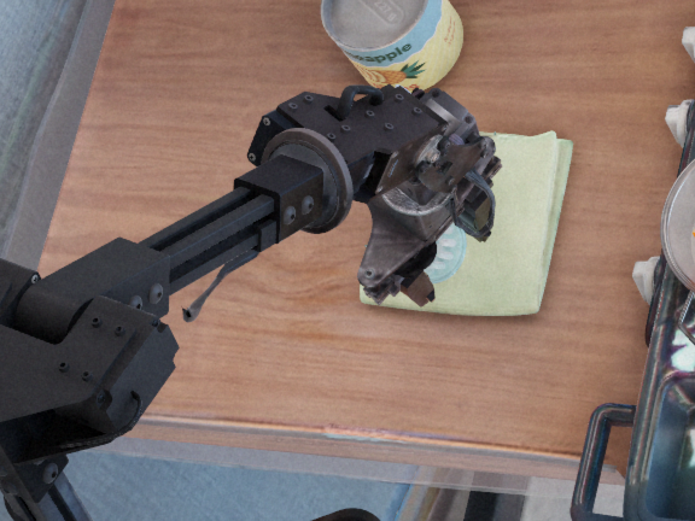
Q1. How far is the spot at (445, 422) from me, looking through this camera? Round it. Answer in a sentence.
A1. Relative to the camera, the spot at (445, 422) sits at a depth of 5 ft.

Q2. is the spot at (590, 128) more distant from the lens than the spot at (372, 130)
Write 1 for yes and 0 for no.
A2. 1

Q3. What distance separates the spot at (184, 74) from the camera? Round it. Answer in a sentence.
A3. The distance between the lens and the spot at (184, 74) is 6 ft.

Q4. 10 ft: is the spot at (648, 359) farther than that from the camera? Write 1 for yes and 0 for no.
A4. 0

Q5. Estimate the distance from the camera to the spot at (483, 69). Round it. Answer in a sentence.
A5. From the lens, the spot at (483, 69) is about 5 ft away.

Q6. What's the camera's distance to the spot at (136, 234)? Round it. Answer in a sentence.
A6. The camera sees the spot at (136, 234) at a depth of 6 ft.

